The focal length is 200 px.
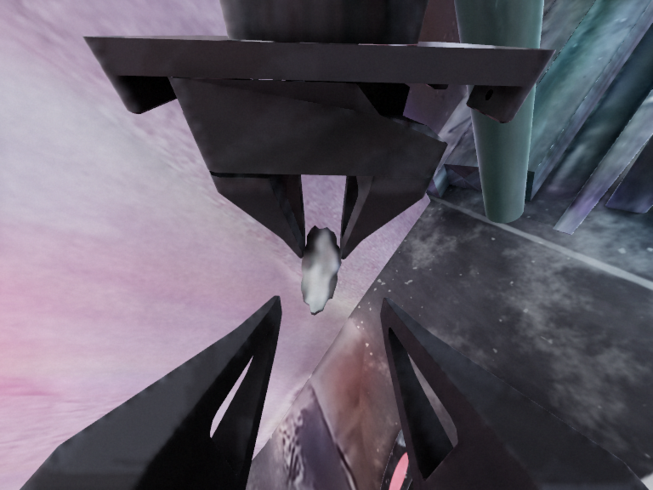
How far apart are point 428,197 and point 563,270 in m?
0.197

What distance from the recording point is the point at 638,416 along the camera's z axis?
0.164 meters

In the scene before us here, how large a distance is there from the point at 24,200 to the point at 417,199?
9.79 inches

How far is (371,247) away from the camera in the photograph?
33.6 centimetres

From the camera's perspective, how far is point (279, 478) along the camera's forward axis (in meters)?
0.324

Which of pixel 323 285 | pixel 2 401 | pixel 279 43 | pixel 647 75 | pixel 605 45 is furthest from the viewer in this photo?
pixel 647 75

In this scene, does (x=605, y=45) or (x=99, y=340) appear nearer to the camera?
(x=99, y=340)

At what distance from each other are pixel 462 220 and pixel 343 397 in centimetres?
34.5

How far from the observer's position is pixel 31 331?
162 millimetres

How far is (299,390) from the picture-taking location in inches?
14.40

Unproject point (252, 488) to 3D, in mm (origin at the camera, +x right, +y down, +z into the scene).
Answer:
(-132, 431, 345)

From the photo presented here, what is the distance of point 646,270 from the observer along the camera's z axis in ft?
0.626

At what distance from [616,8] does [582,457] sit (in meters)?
0.520

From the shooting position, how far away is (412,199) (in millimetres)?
66

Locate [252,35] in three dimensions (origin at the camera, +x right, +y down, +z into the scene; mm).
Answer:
(-17, -48, 45)

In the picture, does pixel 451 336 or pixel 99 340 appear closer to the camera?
pixel 99 340

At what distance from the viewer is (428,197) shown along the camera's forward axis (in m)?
0.371
